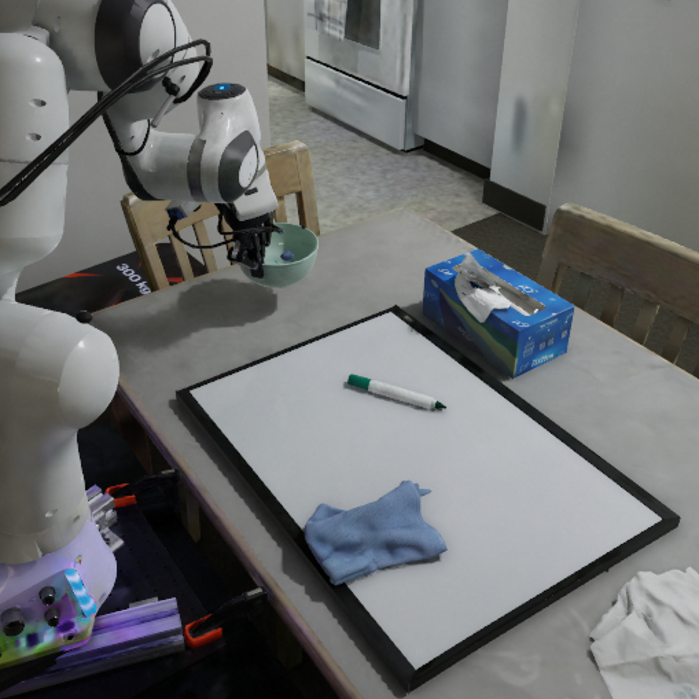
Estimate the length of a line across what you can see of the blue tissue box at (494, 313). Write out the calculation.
Real size: about 15.2 cm
Opposite edges: (473, 349), (518, 273)
Apparent size = sqrt((518 - 473)^2 + (349 - 273)^2) = 88 px
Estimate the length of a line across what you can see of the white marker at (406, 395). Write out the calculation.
Real size: about 11.9 cm
Opposite edges: (369, 385), (446, 407)
Apparent size = sqrt((446 - 369)^2 + (407 - 385)^2) = 80 px
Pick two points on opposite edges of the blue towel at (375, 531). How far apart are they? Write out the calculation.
Real size: about 15.1 cm
Opposite edges: (310, 549), (422, 518)
Apparent size = sqrt((422 - 310)^2 + (549 - 518)^2) = 116 px
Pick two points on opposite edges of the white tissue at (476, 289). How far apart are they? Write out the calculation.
Real size: about 6.3 cm
Opposite edges: (462, 302), (490, 278)
Apparent size = sqrt((490 - 462)^2 + (302 - 278)^2) = 37 px
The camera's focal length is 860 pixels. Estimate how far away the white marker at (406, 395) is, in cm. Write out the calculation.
Depth = focal length * real size / apparent size = 860 * 11.9 / 80 = 127.9 cm
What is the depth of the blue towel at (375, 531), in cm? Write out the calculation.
Depth = focal length * real size / apparent size = 860 * 15.1 / 116 = 111.9 cm
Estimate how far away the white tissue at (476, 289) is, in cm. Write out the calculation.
Depth = focal length * real size / apparent size = 860 * 6.3 / 37 = 146.4 cm
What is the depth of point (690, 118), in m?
2.566
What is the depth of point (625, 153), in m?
2.803
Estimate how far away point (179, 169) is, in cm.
118.2
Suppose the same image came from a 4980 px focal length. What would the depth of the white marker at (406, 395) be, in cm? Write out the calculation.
Depth = focal length * real size / apparent size = 4980 * 11.9 / 80 = 740.8 cm
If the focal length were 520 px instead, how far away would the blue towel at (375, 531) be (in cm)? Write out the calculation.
Depth = focal length * real size / apparent size = 520 * 15.1 / 116 = 67.7 cm
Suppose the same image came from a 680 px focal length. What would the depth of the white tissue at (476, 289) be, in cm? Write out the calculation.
Depth = focal length * real size / apparent size = 680 * 6.3 / 37 = 115.8 cm
